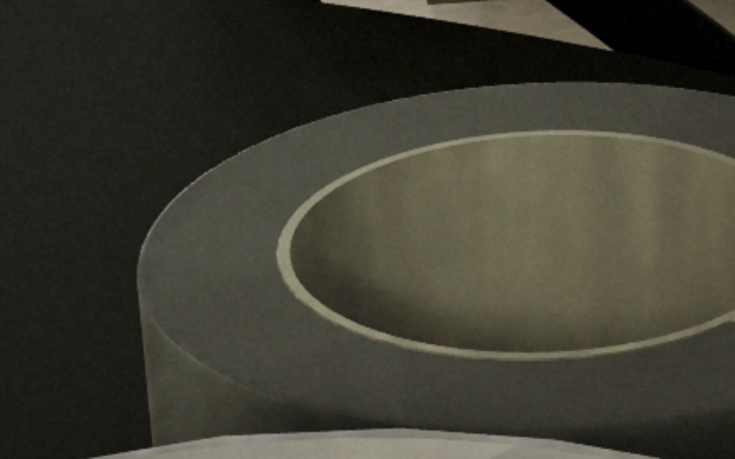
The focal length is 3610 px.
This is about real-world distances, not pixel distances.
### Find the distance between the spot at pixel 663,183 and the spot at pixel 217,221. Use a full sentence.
The straight-line distance between the spot at pixel 663,183 and the spot at pixel 217,221 is 2.8 inches.

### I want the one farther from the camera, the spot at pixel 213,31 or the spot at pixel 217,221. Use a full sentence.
Of the spot at pixel 213,31 and the spot at pixel 217,221, the more remote from the camera is the spot at pixel 213,31.

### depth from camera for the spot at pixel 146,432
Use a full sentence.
The range from the camera to the spot at pixel 146,432 is 23.4 inches.

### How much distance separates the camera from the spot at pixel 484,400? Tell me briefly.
The depth of the spot at pixel 484,400 is 19.3 inches.

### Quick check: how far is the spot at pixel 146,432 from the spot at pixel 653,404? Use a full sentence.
Measured in 3D, the distance from the spot at pixel 146,432 to the spot at pixel 653,404 is 5.2 inches.

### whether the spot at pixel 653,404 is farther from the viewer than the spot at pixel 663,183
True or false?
False.

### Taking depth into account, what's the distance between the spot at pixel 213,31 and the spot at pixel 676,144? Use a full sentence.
The actual distance between the spot at pixel 213,31 and the spot at pixel 676,144 is close to 8.2 inches.

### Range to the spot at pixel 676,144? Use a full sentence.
The range from the camera to the spot at pixel 676,144 is 22.2 inches.

